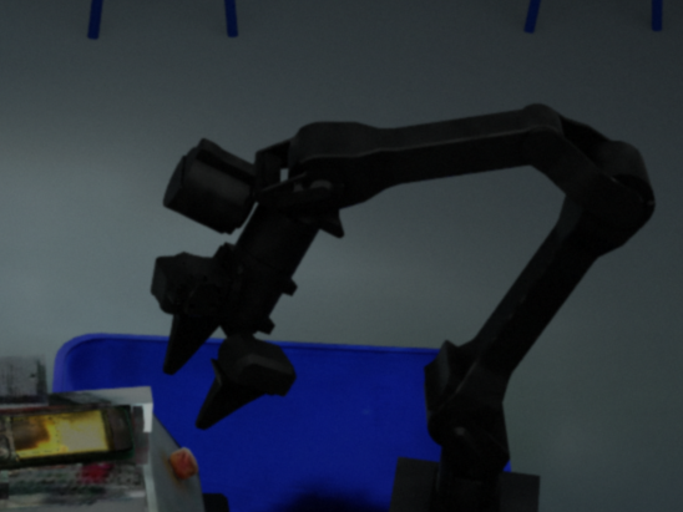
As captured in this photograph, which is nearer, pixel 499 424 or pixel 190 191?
pixel 190 191

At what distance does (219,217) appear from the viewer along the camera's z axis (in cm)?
165.6

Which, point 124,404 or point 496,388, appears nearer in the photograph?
point 496,388

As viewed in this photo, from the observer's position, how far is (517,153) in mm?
1637

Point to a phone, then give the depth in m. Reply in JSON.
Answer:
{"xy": [50, 432], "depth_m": 1.847}

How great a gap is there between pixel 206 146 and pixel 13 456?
37.6cm

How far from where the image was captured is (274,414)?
255.5 cm

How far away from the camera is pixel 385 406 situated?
2.546 m

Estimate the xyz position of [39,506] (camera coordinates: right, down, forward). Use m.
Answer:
(-0.280, 0.232, 1.817)

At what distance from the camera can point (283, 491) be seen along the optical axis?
2.630 metres

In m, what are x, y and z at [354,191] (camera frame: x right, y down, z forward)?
(0.011, -0.054, 1.641)

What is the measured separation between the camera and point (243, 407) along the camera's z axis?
100.26 inches

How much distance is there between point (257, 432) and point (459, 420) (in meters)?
0.847

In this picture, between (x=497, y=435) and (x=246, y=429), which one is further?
(x=246, y=429)

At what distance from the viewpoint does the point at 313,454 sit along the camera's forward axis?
2.594 metres

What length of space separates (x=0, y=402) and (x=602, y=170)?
0.652 meters

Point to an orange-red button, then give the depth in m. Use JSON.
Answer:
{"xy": [177, 460], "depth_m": 2.017}

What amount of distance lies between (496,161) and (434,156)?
5.2 cm

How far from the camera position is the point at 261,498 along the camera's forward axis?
2633 mm
